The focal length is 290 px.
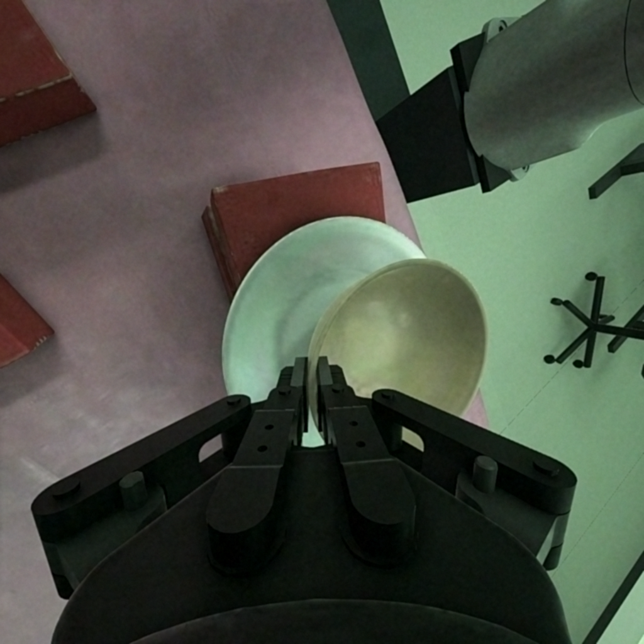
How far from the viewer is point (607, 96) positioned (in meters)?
0.26

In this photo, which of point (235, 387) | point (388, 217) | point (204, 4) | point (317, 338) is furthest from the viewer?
point (388, 217)

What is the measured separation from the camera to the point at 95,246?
234 mm

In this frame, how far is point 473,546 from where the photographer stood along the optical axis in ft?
0.17

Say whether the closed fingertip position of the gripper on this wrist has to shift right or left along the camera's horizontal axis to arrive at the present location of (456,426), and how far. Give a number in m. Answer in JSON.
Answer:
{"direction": "right", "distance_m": 0.046}

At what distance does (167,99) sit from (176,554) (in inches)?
12.06

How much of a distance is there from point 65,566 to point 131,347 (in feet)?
0.76

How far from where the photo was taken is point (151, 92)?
230 millimetres

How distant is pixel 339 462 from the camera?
0.07 meters

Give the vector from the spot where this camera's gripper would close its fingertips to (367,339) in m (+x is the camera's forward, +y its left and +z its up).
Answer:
(0.050, -0.037, 0.017)

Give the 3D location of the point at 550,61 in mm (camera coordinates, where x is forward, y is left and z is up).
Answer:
(279, -222, 252)

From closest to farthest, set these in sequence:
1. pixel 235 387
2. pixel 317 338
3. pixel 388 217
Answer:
pixel 317 338
pixel 235 387
pixel 388 217

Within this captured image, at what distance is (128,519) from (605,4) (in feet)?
1.51

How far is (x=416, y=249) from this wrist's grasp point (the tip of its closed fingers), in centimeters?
12.5

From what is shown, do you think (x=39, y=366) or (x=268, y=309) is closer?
(x=268, y=309)

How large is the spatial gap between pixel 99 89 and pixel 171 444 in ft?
0.92

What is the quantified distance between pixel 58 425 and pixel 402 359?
0.961 feet

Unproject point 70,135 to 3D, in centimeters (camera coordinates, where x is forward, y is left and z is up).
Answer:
(21.5, 18.9, 14.0)

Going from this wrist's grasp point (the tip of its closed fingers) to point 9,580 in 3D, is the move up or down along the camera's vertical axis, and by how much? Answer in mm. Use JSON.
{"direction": "down", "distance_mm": 197}

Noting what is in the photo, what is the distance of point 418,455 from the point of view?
10.3 centimetres

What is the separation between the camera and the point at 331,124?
0.29 meters

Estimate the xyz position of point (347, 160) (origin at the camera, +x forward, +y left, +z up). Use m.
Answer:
(0.308, -0.027, 0.173)

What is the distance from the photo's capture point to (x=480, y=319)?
17.1 centimetres

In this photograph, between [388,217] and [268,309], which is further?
[388,217]

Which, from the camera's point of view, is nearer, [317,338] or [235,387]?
[317,338]

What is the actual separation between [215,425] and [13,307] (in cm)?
21.9

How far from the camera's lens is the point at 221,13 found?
239 millimetres
